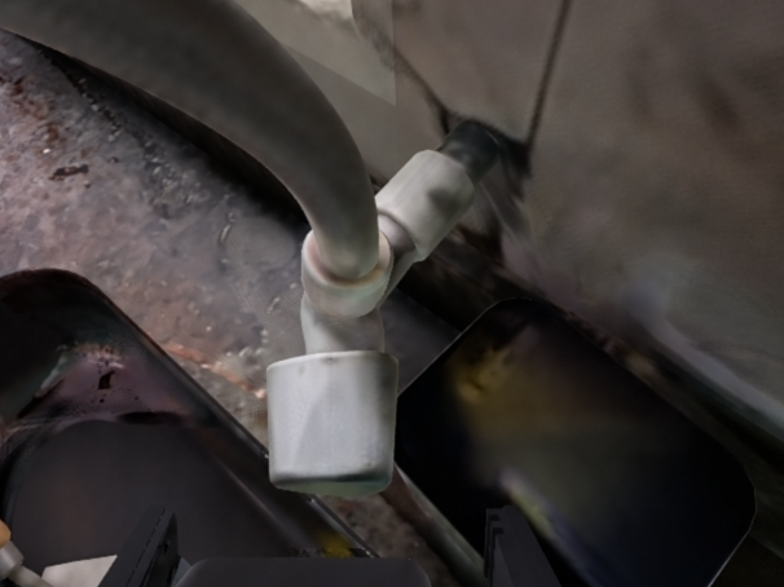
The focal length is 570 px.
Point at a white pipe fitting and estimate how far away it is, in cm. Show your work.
Location: (312, 396)
Endpoints: (332, 352), (332, 494)
Size in the image = 494 - 352 = 142 px
Real size ≈ 4.5 cm
Depth = focal length * real size / size in the image = 570 * 4.5 / 142 = 18.1 cm
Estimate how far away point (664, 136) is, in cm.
17.8
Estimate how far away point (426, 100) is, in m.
0.246
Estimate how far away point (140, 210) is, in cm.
43.6
